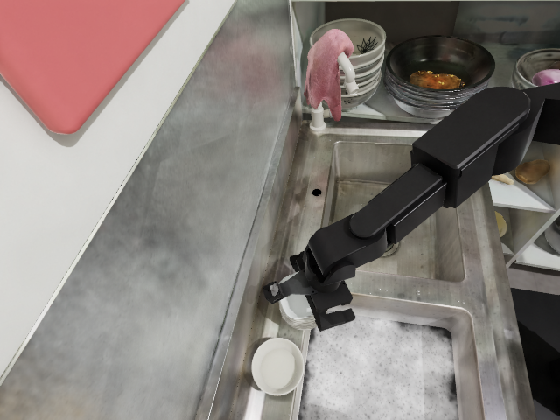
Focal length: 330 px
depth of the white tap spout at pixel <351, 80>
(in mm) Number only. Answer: 682
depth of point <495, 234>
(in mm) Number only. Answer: 709
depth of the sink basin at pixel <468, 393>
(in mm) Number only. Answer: 596
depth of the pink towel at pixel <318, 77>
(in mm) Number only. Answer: 729
